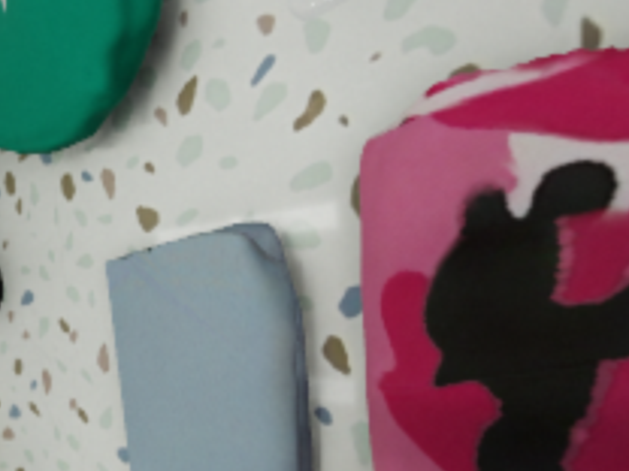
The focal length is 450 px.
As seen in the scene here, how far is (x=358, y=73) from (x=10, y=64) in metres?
0.20

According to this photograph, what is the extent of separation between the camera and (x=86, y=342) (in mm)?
275

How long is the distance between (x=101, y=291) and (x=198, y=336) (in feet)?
0.32

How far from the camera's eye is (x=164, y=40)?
0.26 m

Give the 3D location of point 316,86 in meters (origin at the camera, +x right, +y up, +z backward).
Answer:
(-0.008, 0.060, -0.225)

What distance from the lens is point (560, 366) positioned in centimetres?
14.2

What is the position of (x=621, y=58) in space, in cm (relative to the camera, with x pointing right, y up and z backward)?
(7.3, 4.1, -15.6)

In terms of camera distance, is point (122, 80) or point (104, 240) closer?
point (122, 80)

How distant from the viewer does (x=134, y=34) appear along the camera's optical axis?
22.8 cm

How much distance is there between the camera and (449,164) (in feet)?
0.53

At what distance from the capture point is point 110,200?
27.1cm

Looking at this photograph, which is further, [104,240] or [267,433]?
[104,240]

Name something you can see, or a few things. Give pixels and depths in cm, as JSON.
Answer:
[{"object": "blue grey folded cloth", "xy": [170, 312], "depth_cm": 22.9}]

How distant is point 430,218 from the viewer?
0.16 meters

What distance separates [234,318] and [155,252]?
62mm

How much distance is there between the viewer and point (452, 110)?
0.17 m

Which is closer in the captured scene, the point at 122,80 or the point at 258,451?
the point at 258,451

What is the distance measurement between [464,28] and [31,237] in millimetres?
289
